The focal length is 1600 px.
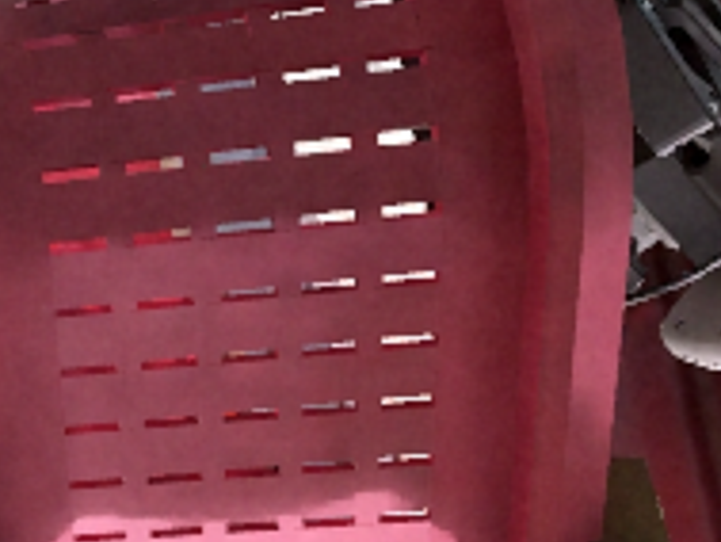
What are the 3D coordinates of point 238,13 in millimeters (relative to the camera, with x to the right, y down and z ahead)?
(-10, -21, 130)

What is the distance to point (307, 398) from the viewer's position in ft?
0.44

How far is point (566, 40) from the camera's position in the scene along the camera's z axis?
122 millimetres

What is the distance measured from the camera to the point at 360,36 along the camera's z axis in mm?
128

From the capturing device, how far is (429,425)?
5.42 inches

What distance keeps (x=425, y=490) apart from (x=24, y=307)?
0.04 metres

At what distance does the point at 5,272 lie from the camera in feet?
0.42

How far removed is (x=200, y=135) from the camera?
12.6cm

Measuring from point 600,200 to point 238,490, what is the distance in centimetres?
4.1

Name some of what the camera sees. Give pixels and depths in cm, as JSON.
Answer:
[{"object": "pink plastic basket", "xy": [150, 475], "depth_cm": 13.7}]

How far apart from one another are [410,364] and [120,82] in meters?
0.03

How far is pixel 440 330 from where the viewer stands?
0.438 feet

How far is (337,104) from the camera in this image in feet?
0.42

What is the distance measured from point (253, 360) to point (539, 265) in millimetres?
25

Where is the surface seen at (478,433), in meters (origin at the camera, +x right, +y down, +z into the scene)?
(0.010, 0.014, 0.139)
